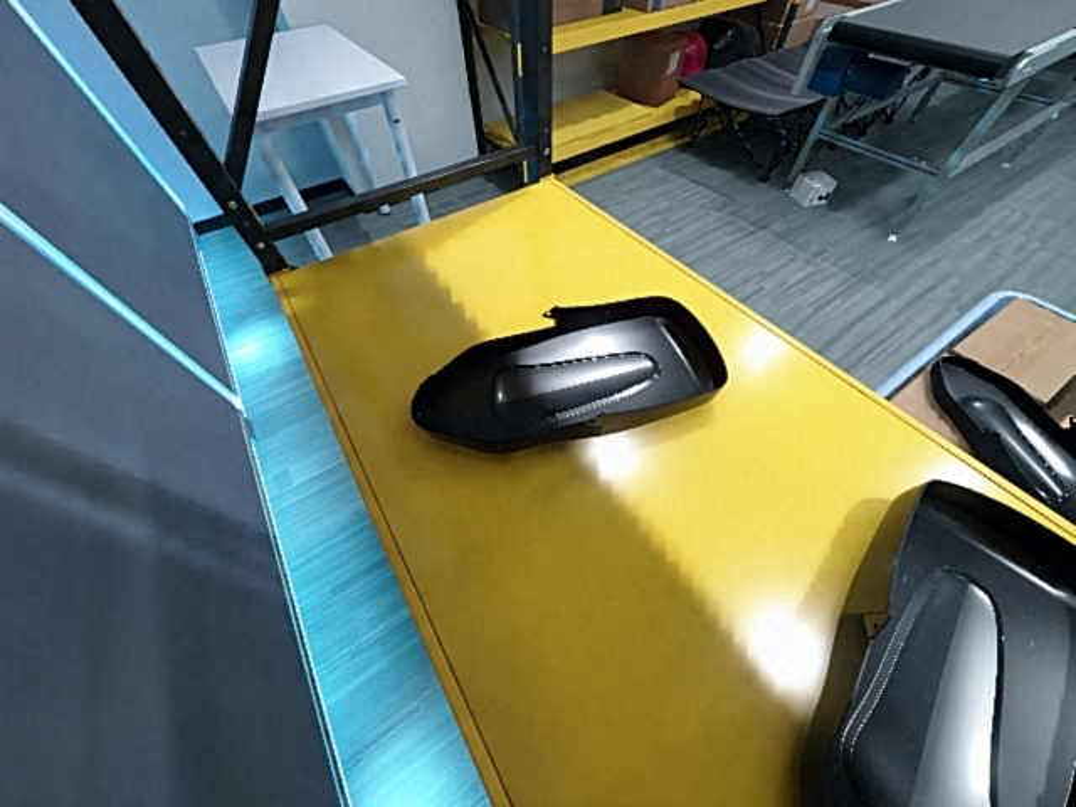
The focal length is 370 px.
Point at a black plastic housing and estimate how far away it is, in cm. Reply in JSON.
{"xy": [654, 337], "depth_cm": 44.0}
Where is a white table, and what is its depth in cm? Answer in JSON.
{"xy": [328, 91], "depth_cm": 105.2}
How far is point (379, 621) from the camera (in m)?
0.959
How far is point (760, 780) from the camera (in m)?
0.235
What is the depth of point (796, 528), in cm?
32.1
